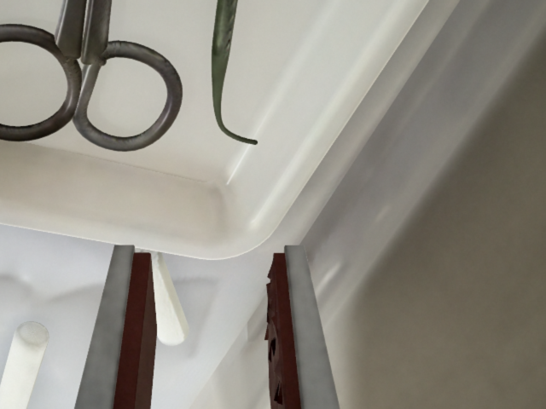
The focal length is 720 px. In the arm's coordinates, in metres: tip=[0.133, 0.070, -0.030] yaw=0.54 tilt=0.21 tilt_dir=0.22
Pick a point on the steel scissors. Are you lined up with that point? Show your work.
Steel scissors: pixel (97, 33)
Spot straight below the gripper: (169, 134)
Gap right in the picture ≈ -0.013 m
Gap up in the picture ≈ 0.030 m
Picture right, in the arm's axes = (cos(yaw), sin(yaw)) = (cos(0.54), sin(0.54)) = (0.858, 0.514)
Picture up, in the arm's axes = (-sin(yaw), cos(yaw)) = (-0.514, 0.858)
Move = gap right × picture right + gap up × picture up = -0.013 × (0.858, 0.514) + 0.030 × (-0.514, 0.858) = (-0.027, 0.019) m
New position = tip + move = (0.133, 0.070) + (-0.027, 0.019) = (0.106, 0.089) m
Distance to move = √((-0.027)² + 0.019²) = 0.033 m
Lined up (within 0.02 m)? 0.033 ≥ 0.02, so no
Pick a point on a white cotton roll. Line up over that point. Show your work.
White cotton roll: pixel (26, 352)
Spot straight below the gripper: (169, 134)
Gap right in the picture ≈ -0.044 m
Gap up in the picture ≈ -0.064 m
Picture right, in the arm's axes = (cos(yaw), sin(yaw)) = (cos(0.54), sin(0.54)) = (0.858, 0.514)
Picture up, in the arm's axes = (-sin(yaw), cos(yaw)) = (-0.514, 0.858)
Move = gap right × picture right + gap up × picture up = -0.044 × (0.858, 0.514) + (-0.064) × (-0.514, 0.858) = (-0.005, -0.078) m
New position = tip + move = (0.133, 0.070) + (-0.005, -0.078) = (0.128, -0.008) m
Distance to move = √((-0.005)² + (-0.078)²) = 0.078 m
Lined up before the move (within 0.02 m)? 0.078 ≥ 0.02, so no
